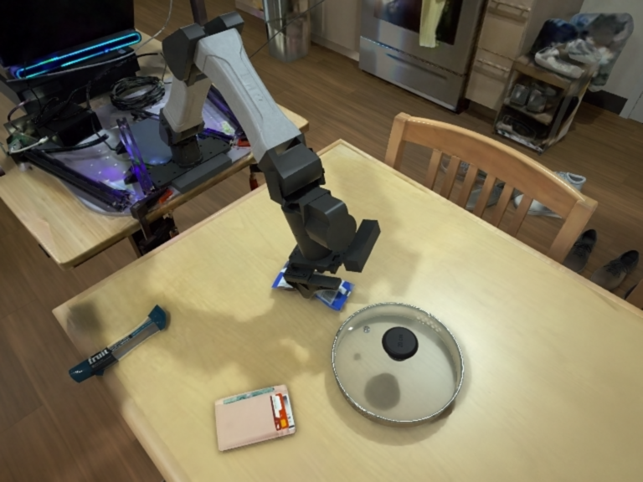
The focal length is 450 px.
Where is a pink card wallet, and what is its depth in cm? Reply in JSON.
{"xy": [255, 410], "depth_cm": 66.9}
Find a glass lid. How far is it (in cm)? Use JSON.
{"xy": [396, 347], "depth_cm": 66.0}
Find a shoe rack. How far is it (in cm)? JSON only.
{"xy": [535, 104], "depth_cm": 222.8}
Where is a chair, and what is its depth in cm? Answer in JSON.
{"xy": [444, 134], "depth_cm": 101.8}
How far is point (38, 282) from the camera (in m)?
1.83
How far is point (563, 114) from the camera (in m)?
2.23
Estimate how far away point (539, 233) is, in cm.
197.5
